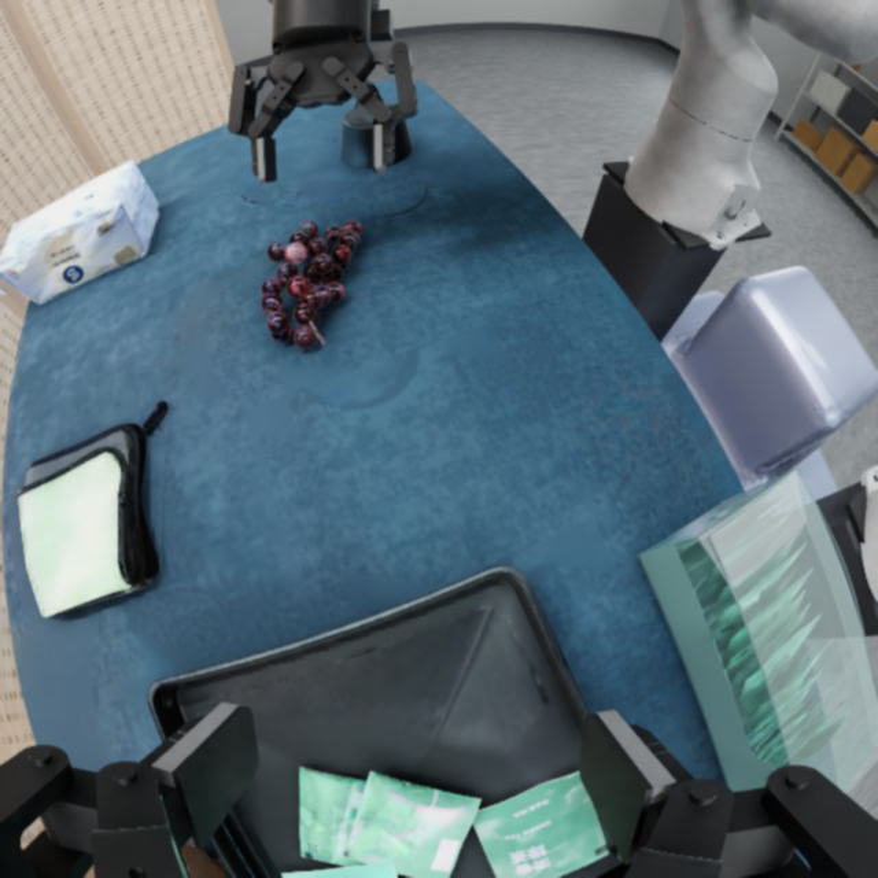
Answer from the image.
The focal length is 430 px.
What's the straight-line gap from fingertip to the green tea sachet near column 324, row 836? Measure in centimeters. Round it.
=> About 23 centimeters
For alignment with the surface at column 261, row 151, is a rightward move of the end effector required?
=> No
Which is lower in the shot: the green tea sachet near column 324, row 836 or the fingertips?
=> The green tea sachet near column 324, row 836
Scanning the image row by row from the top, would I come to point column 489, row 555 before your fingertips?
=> Yes
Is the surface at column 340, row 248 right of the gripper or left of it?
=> Left
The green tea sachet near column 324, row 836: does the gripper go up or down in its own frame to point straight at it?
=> Down
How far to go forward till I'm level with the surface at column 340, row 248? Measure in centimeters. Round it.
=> About 23 centimeters
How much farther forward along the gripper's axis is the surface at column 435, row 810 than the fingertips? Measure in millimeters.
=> About 135 millimeters
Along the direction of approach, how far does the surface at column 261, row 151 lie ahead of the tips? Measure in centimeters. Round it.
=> About 13 centimeters
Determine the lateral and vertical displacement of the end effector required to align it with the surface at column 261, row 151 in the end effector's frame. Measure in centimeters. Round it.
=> Left: 13 centimeters, up: 32 centimeters
